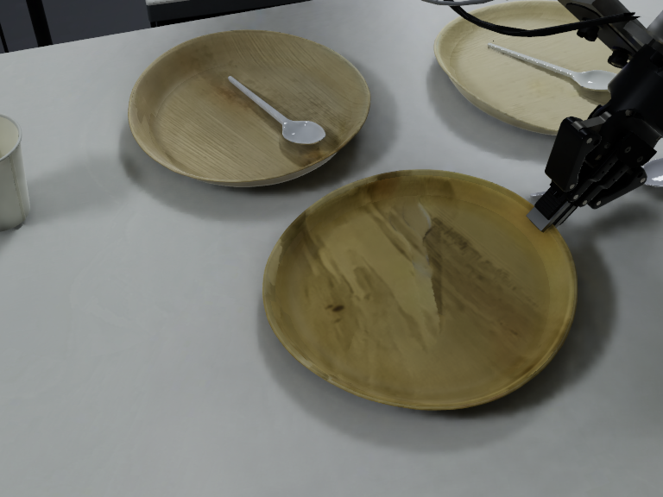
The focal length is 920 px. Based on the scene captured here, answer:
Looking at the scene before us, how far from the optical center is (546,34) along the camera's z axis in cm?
73.7

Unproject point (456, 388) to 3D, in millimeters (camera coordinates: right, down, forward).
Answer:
(97, 110, 726)

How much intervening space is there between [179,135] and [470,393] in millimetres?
414

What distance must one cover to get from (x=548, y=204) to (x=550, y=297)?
0.269ft

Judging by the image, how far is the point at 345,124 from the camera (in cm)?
95.1

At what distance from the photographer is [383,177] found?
85.1 cm

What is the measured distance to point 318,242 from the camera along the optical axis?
824 millimetres

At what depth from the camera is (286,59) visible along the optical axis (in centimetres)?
102.5

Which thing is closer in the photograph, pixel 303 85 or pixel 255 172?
pixel 255 172

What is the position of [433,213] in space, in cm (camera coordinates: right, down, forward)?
(9.3, -3.2, 84.4)

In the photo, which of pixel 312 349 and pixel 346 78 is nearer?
pixel 312 349

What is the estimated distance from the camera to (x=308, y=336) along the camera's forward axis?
75.9 cm

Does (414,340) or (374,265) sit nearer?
(414,340)

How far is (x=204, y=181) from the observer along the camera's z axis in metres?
0.881

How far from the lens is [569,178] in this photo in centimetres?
76.4

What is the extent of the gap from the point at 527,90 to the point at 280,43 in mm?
273

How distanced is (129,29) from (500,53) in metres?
1.595
